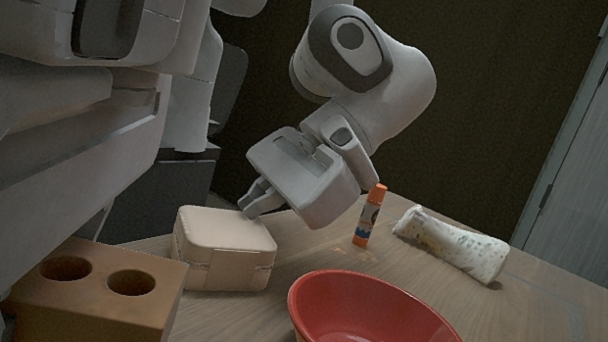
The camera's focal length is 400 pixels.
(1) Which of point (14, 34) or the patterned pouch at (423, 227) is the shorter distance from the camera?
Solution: point (14, 34)
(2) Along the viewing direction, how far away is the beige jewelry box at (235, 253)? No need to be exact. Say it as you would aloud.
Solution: forty centimetres
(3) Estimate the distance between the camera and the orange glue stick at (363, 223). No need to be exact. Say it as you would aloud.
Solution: sixty-three centimetres
